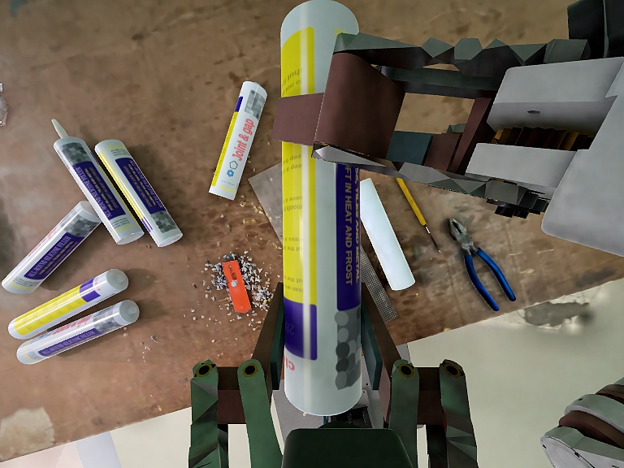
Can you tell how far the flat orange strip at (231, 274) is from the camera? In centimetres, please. ~48.3 centimetres
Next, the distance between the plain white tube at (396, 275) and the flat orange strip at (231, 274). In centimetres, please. ~32.4 centimetres
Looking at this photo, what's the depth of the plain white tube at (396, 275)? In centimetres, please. ~44.5 centimetres
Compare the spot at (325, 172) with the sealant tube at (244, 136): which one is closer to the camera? the spot at (325, 172)
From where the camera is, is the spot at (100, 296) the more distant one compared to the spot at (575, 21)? yes
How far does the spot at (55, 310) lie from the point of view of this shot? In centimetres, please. ~45.1 centimetres
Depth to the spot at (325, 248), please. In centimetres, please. ~12.3 centimetres
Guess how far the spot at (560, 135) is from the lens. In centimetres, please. ~5.6 centimetres
